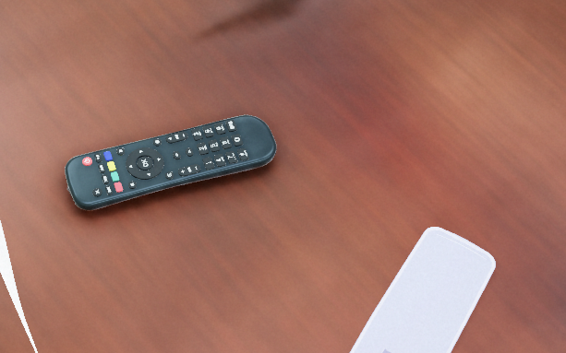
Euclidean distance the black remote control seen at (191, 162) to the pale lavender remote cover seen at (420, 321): 189 mm
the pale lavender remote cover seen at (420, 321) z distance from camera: 768 mm
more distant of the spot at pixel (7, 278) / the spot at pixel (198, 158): the spot at pixel (198, 158)
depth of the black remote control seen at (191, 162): 808 mm
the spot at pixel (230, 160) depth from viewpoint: 810 mm
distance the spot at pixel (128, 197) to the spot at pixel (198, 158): 56 mm
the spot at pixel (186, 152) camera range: 811 mm
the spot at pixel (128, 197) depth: 793 mm
